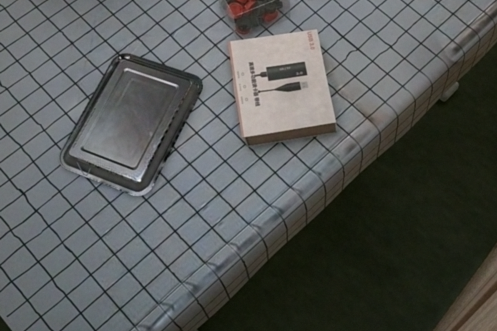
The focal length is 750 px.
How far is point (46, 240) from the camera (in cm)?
122.1
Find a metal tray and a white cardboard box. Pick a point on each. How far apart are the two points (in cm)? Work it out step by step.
Metal tray: at (151, 104), depth: about 132.3 cm
White cardboard box: at (278, 73), depth: about 132.4 cm
Offset across the image: about 23.2 cm
Depth offset = 132.4 - 132.3 = 0.1 cm
Total distance = sqrt(offset across the image^2 + depth offset^2) = sqrt(23.2^2 + 0.1^2) = 23.2 cm
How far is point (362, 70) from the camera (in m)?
1.385
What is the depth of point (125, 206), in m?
1.252
